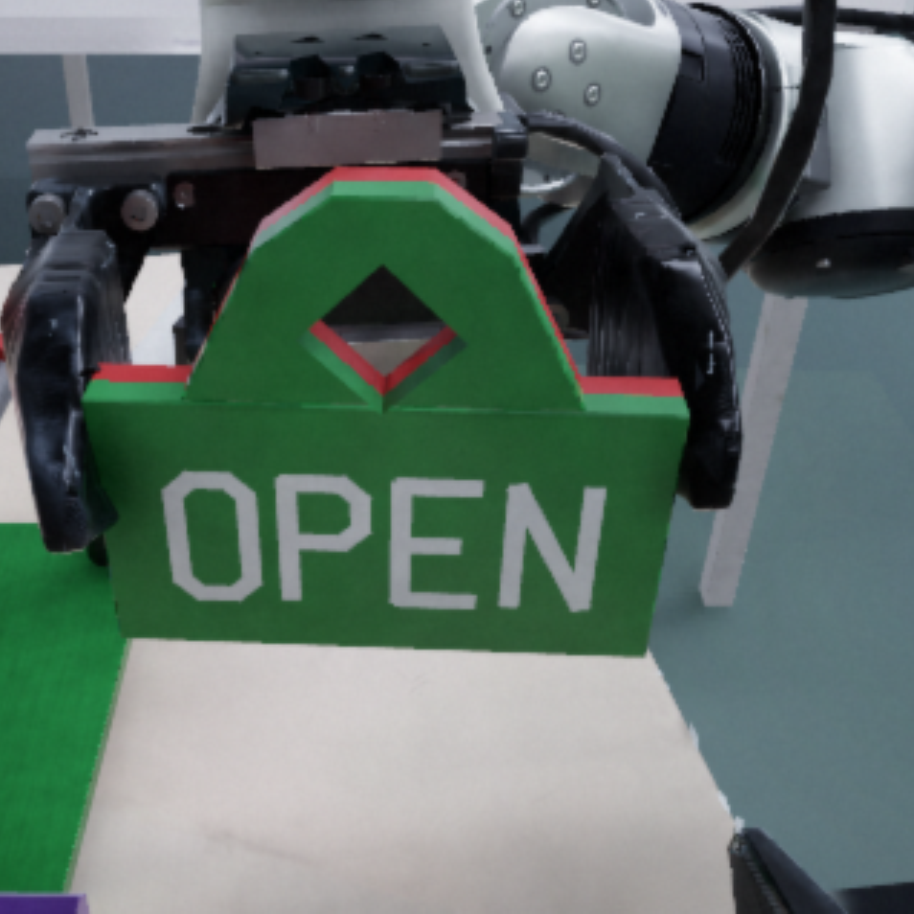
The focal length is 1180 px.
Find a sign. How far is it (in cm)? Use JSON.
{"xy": [469, 475], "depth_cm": 13.1}
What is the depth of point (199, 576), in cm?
14.2
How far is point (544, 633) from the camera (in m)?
0.14
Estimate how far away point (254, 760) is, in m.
0.42
